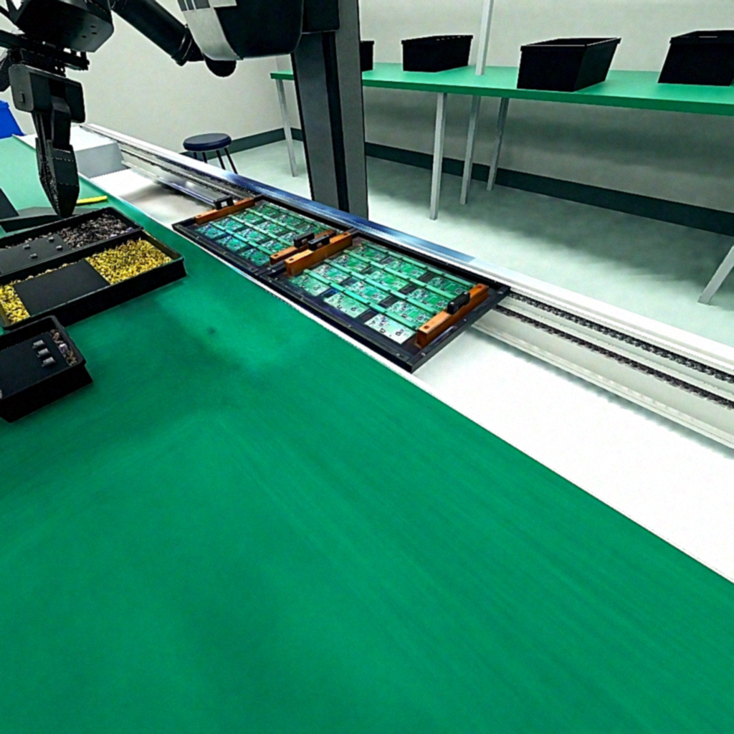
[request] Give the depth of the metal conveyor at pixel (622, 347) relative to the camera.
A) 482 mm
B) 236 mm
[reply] A
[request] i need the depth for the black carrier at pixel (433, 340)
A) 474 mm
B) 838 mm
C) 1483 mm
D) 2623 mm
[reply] A
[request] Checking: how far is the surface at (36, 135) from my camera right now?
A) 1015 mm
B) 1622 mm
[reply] B
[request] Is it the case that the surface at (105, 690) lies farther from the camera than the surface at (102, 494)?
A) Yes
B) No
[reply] B
